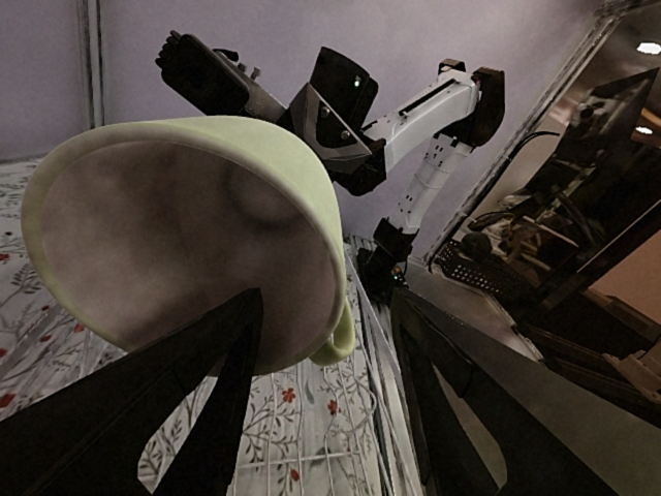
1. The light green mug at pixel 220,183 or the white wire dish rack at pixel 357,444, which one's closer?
the light green mug
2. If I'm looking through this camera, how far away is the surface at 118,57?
roughly 22.7 inches
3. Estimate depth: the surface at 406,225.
roughly 20.0 inches
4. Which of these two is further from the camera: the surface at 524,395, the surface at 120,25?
the surface at 120,25
